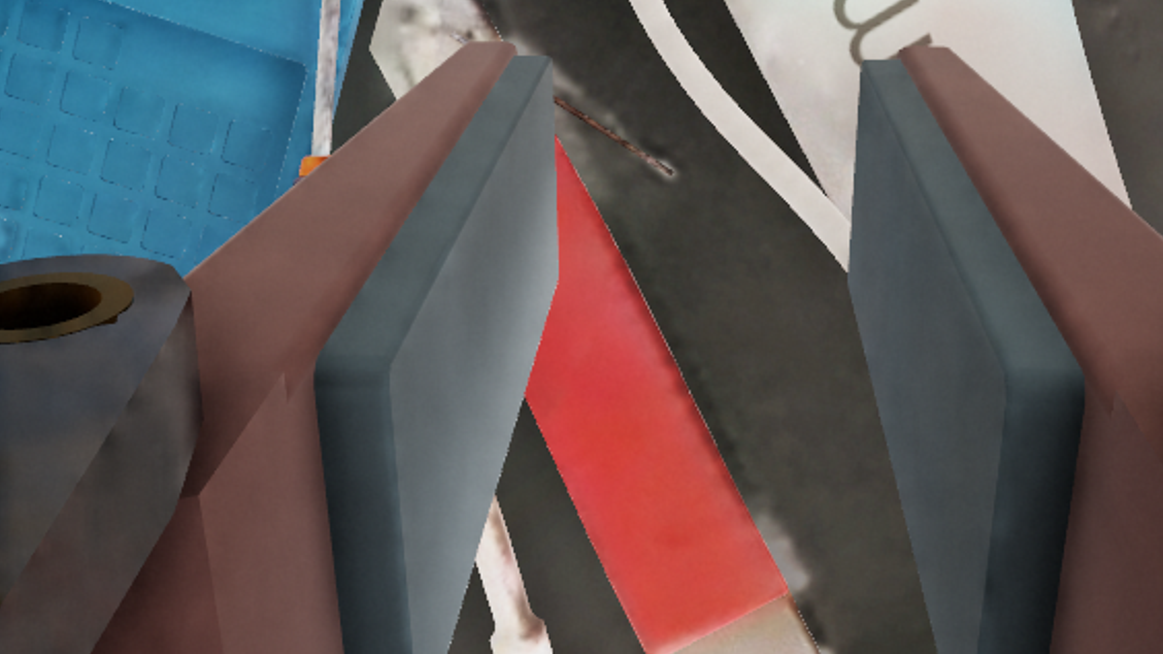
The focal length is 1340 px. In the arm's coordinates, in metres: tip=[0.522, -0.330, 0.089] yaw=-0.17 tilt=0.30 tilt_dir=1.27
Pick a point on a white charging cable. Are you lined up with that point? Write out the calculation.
White charging cable: pixel (743, 135)
Where the gripper would land: (681, 174)
Offset right in the image: about 0.007 m
Offset up in the image: about 0.005 m
Image right, in the arm's axes = (cos(yaw), sin(yaw)) = (cos(-0.17), sin(-0.17)) = (0.986, -0.169)
Image up, in the arm's axes = (-sin(yaw), cos(yaw)) = (0.169, 0.986)
Move = offset right * image right + offset up * image up = 0.007 * (0.986, -0.169) + 0.005 * (0.169, 0.986) = (0.008, 0.004) m
Target = tip + move = (0.522, -0.330) + (0.008, 0.004) = (0.530, -0.326) m
Length of the move = sqrt(0.008^2 + 0.004^2) = 0.009 m
Lined up (within 0.02 m)? 0.009 < 0.02, so yes
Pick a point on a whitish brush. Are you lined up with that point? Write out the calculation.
Whitish brush: pixel (512, 615)
Where the gripper would land: (681, 174)
Offset right in the image: about -0.024 m
Offset up in the image: about -0.066 m
Image right, in the arm's axes = (cos(yaw), sin(yaw)) = (cos(-0.17), sin(-0.17)) = (0.986, -0.169)
Image up, in the arm's axes = (-sin(yaw), cos(yaw)) = (0.169, 0.986)
Move = offset right * image right + offset up * image up = -0.024 * (0.986, -0.169) + (-0.066) * (0.169, 0.986) = (-0.035, -0.061) m
Target = tip + move = (0.522, -0.330) + (-0.035, -0.061) = (0.487, -0.391) m
Length of the move = sqrt((-0.035)^2 + (-0.061)^2) = 0.070 m
Lined up (within 0.02 m)? 0.070 >= 0.02, so no
